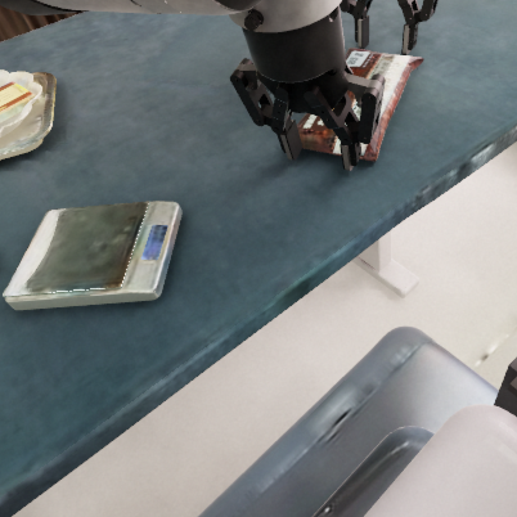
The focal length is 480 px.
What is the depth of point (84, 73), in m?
0.675
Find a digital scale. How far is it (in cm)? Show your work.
Pixel: (58, 264)
Edge pixels: (20, 260), (173, 248)
Apparent size = √((173 − 20)² + (260 − 248)²) = 153 px
Actual size ≈ 13.0 cm
Distance from the camera = focal length × actual size ÷ apparent size = 480 × 13.0 ÷ 153 = 40.8 cm
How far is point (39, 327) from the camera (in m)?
0.388
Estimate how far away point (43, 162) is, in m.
0.540
